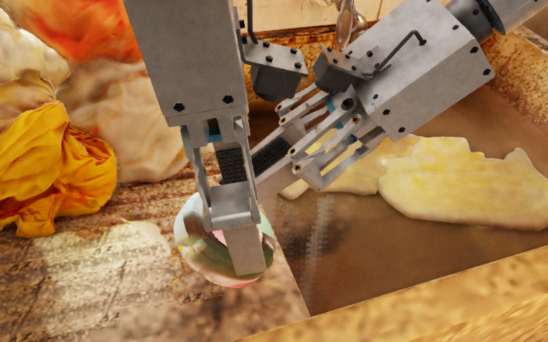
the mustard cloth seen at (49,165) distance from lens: 0.41 m
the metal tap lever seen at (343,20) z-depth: 0.60 m
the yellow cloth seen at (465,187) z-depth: 0.62 m
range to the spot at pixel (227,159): 0.31 m
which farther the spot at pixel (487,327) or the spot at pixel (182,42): the spot at pixel (487,327)
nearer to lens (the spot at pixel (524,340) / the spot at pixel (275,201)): the spot at pixel (524,340)
